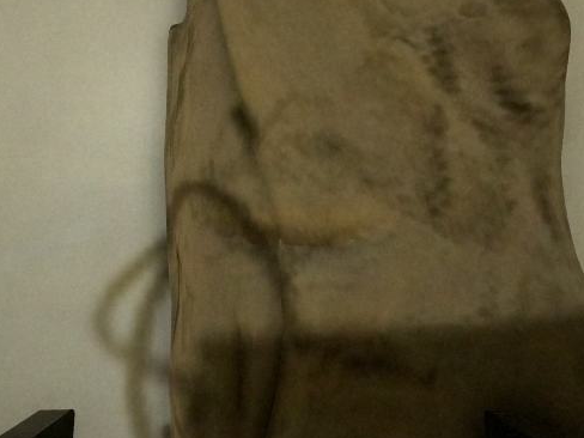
Q: So how far away from us is pixel (545,388) in this picture? Round it. Spell it out.
A: Four inches
Q: Determine whether pixel (336,387) or pixel (31,85) is closer to the camera.
A: Pixel (336,387)
Q: Depth estimate for pixel (486,299), please. Round it. Spell it out.
A: Four inches
Q: depth of pixel (225,181)
Round it. Spell it out.
A: Five inches
